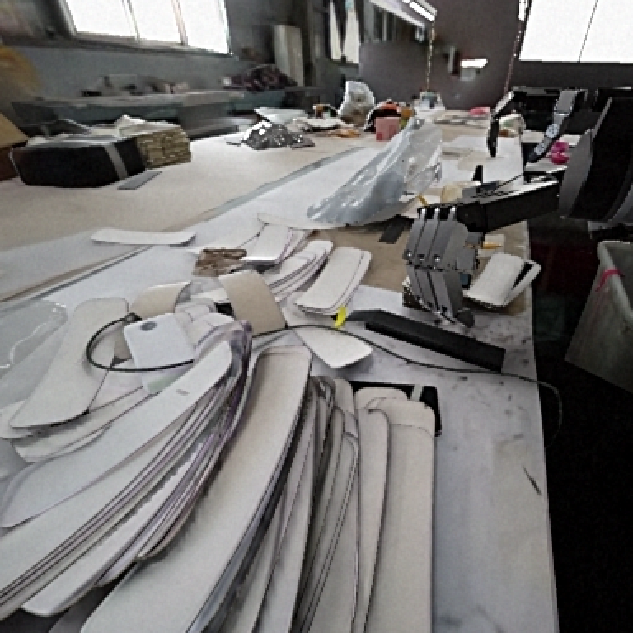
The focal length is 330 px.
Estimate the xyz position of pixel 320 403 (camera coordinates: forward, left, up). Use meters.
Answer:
(0.382, -0.014, -0.097)

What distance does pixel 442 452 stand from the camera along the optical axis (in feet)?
1.234

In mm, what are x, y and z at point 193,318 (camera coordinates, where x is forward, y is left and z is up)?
(597, 185, -2)

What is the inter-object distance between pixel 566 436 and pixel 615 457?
0.393 feet

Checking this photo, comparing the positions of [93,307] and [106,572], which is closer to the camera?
[106,572]

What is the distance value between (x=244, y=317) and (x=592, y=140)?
20.47 inches

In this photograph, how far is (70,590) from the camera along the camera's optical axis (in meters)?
0.266

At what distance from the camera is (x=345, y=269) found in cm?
72.7

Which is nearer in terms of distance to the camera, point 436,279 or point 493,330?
point 436,279

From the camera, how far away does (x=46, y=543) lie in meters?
0.313

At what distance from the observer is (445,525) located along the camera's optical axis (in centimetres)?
31.7

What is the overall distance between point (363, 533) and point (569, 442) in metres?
0.684

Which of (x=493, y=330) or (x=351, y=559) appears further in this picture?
(x=493, y=330)

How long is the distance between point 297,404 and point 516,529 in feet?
0.823

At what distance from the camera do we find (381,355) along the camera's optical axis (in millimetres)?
518

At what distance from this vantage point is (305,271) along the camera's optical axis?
2.376ft

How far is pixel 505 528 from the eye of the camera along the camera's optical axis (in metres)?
0.304
